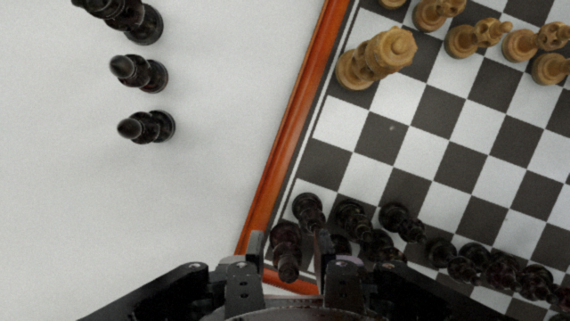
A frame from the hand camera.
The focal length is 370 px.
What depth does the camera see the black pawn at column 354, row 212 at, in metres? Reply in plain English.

From where the picture was taken, the black pawn at column 354, row 212 is about 0.322m away.

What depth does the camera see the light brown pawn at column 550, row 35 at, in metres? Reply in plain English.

From where the picture was taken, the light brown pawn at column 550, row 35 is about 0.275m away.

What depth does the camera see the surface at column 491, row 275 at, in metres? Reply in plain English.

From where the picture was taken, the surface at column 491, row 275 is about 0.303m away.

